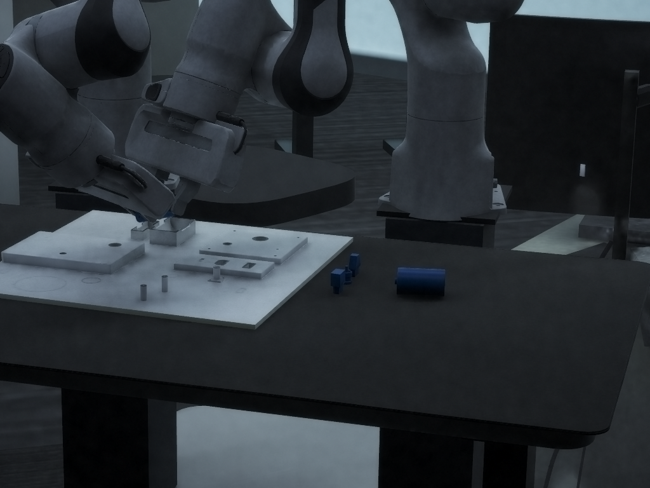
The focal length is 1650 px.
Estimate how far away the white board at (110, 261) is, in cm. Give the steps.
Physical size ≈ 38.8 cm
Endpoints: (5, 249), (305, 283)
Size in pixels = sqrt((305 - 5)^2 + (283 - 249)^2) = 302 px
Distance from the camera = focal length * physical size / size in pixels = 1650 * 38.8 / 302 = 212.0 cm
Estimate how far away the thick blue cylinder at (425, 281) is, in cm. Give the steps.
Physical size ≈ 6.2 cm
Endpoints: (394, 280), (444, 283)
Size in pixels = sqrt((444 - 394)^2 + (283 - 280)^2) = 50 px
Distance from the camera = focal length * physical size / size in pixels = 1650 * 6.2 / 50 = 204.6 cm
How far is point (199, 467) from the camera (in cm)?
276.3
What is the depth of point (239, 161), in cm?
199.9
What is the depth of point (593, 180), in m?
2.976
